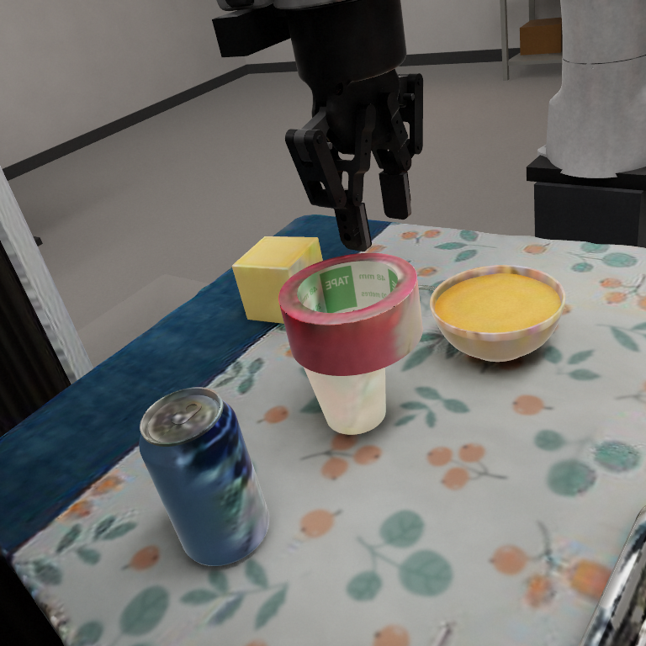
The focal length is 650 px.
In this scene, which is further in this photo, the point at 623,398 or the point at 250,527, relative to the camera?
the point at 623,398

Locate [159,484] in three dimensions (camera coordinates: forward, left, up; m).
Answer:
(0.418, 0.105, -0.103)

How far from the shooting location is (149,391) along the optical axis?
2.144ft

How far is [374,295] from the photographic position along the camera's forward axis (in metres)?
0.538

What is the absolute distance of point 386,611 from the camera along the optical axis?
40.4 centimetres

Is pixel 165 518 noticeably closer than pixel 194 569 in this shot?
No

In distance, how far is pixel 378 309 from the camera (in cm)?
45.8

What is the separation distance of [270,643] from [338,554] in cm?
7.3

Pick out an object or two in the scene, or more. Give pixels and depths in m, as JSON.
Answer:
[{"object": "blue drink can", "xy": [219, 526], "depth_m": 0.433}, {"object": "red tape roll", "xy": [397, 328], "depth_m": 0.468}, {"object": "bowl", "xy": [482, 344], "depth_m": 0.550}]

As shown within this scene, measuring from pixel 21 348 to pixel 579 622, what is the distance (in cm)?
56.1

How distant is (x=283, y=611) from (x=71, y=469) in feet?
0.846

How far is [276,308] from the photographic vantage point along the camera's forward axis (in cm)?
70.6

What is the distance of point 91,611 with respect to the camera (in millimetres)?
445

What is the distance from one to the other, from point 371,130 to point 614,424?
0.943ft

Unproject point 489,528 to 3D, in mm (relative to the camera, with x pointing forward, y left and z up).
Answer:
(441, -113, -139)

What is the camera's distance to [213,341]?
71.2 centimetres

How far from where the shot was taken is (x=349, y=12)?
1.294 feet

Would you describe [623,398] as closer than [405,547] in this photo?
No
